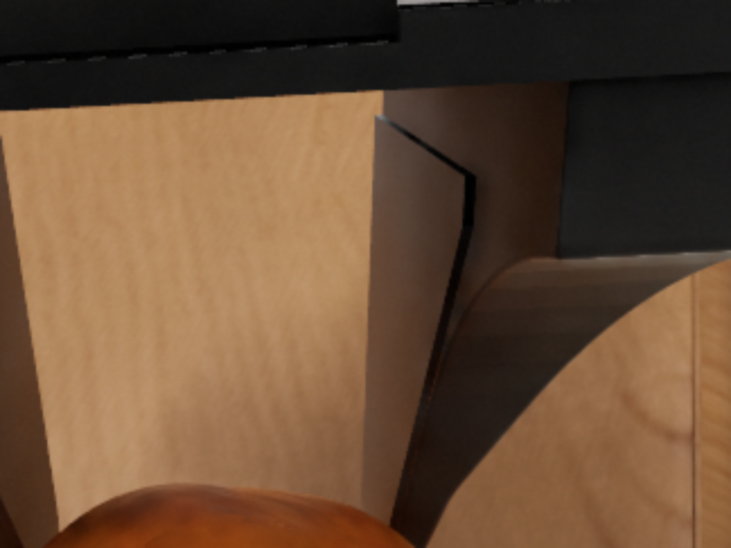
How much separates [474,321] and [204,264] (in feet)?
0.651

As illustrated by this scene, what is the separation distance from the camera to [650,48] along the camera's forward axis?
91 mm

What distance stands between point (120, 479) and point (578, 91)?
8.30 inches

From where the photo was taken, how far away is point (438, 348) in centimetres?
13.9

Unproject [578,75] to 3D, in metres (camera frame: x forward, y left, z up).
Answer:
(0.091, -0.013, 0.013)

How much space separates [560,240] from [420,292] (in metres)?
0.054

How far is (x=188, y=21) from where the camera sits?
0.089 meters

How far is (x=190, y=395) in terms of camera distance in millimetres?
299

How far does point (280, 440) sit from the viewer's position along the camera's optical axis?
293 mm

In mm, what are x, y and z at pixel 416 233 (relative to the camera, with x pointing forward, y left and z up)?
(151, -5, 4)

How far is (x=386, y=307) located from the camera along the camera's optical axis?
17.5cm

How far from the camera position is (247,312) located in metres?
0.314

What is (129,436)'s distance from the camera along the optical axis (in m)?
0.291

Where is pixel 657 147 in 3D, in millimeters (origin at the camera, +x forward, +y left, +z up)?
(93, -19, 8)

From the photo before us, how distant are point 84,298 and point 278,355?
1.88 inches

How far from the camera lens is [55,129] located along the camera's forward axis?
34.7 centimetres
